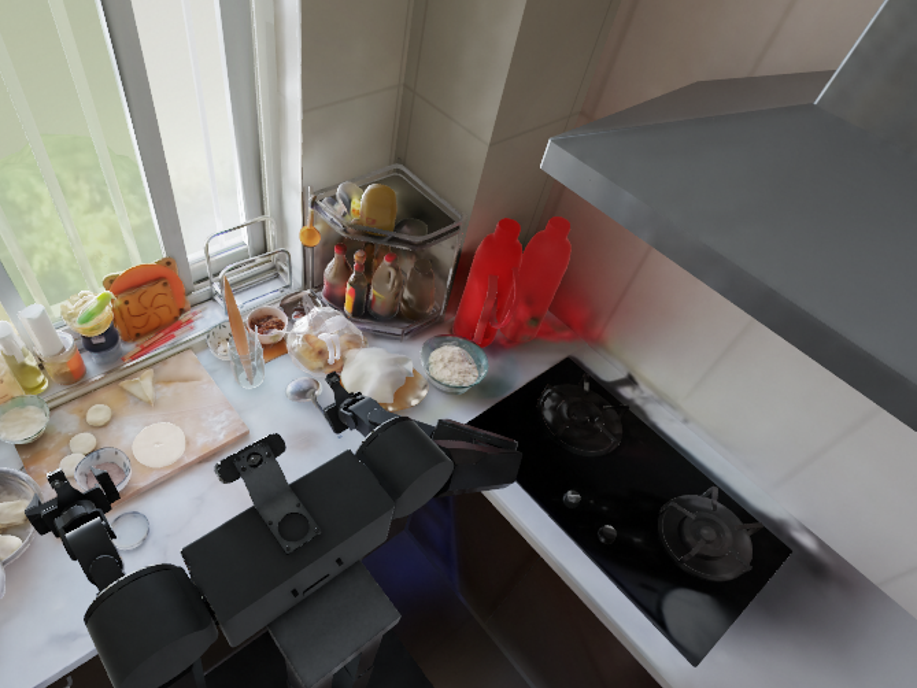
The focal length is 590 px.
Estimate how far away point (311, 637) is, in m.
0.79
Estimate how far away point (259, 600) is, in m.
0.71
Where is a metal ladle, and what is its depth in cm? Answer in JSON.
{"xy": [306, 384], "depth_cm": 155.7}
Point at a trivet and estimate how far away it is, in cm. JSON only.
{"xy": [148, 309], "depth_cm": 155.0}
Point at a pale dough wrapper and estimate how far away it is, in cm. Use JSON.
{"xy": [172, 443], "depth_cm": 142.1}
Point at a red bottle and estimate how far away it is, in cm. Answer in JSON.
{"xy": [492, 281], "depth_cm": 152.6}
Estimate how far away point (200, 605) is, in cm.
71.6
